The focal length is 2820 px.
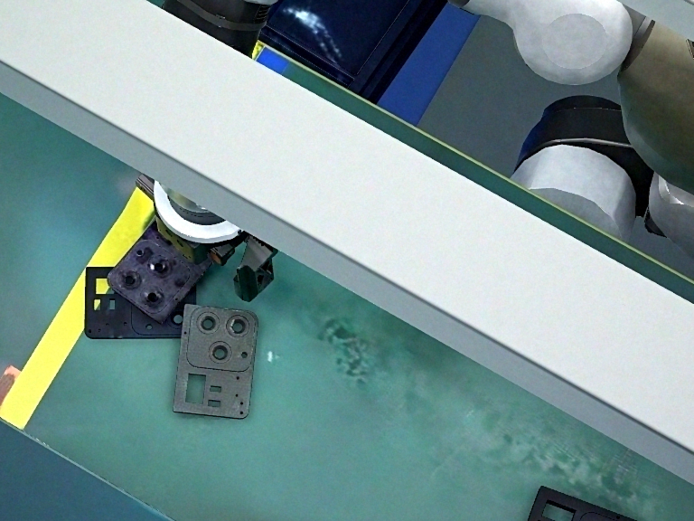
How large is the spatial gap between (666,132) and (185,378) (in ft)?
1.30

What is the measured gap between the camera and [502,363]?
83.7 centimetres

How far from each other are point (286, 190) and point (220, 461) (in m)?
1.04

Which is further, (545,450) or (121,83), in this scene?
(545,450)

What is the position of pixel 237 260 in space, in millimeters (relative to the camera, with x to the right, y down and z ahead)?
(-74, 0, 1902)

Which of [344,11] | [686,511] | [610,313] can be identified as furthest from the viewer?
[344,11]

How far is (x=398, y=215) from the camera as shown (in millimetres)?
833

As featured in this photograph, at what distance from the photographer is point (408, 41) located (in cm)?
216.9

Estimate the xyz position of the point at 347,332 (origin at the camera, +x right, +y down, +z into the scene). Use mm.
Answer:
(0, 48, 1886)

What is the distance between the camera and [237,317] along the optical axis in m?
1.88

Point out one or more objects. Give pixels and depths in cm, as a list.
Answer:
- dark plate (181, 269): 189.1 cm
- grey bracket plate (200, 349): 187.5 cm

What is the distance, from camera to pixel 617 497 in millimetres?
1853

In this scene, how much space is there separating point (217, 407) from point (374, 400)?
10.4 centimetres

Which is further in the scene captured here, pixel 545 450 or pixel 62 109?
pixel 545 450

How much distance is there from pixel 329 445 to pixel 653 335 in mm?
1049

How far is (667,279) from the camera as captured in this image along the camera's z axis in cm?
190.0

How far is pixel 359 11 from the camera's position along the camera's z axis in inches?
85.79

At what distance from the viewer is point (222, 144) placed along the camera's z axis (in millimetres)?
840
